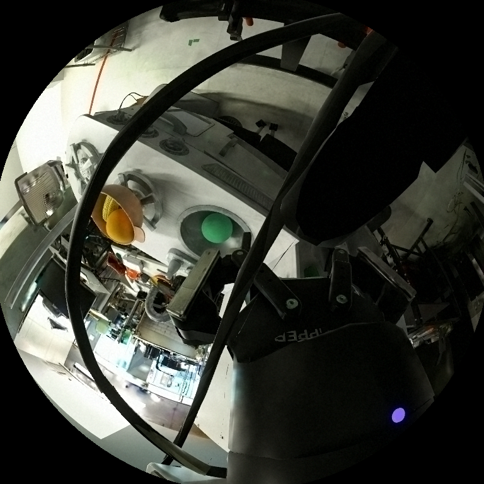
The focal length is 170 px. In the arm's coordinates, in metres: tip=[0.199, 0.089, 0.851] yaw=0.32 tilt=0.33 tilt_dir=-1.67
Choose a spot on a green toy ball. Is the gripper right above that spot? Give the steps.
Green toy ball: pixel (216, 225)
Spot straight below the gripper: (276, 128)
Gap right in the image: about -0.112 m
Gap up in the image: about -0.088 m
Image right, in the arm's axes = (cos(yaw), sin(yaw)) = (cos(0.32), sin(0.32)) = (0.949, 0.315)
Image up, in the arm's axes = (-sin(yaw), cos(yaw)) = (-0.315, 0.949)
Move = gap right * image right + gap up * image up = -0.112 * (0.949, 0.315) + (-0.088) * (-0.315, 0.949) = (-0.079, -0.119) m
Target = tip + move = (0.199, 0.089) + (-0.079, -0.119) = (0.120, -0.030) m
Length of the move = sqrt((-0.079)^2 + (-0.119)^2) = 0.143 m
Lined up (within 0.02 m)? 0.143 >= 0.02, so no
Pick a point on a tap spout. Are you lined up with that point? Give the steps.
Tap spout: pixel (159, 317)
Spot straight below the gripper: (276, 128)
Gap right in the image: about -0.216 m
Gap up in the image: about -0.210 m
Image right, in the arm's axes = (cos(yaw), sin(yaw)) = (cos(0.32), sin(0.32)) = (0.949, 0.315)
Image up, in the arm's axes = (-sin(yaw), cos(yaw)) = (-0.315, 0.949)
Move = gap right * image right + gap up * image up = -0.216 * (0.949, 0.315) + (-0.210) * (-0.315, 0.949) = (-0.139, -0.267) m
Target = tip + move = (0.199, 0.089) + (-0.139, -0.267) = (0.060, -0.178) m
Length of the move = sqrt((-0.139)^2 + (-0.267)^2) = 0.301 m
Lined up (within 0.02 m)? 0.301 >= 0.02, so no
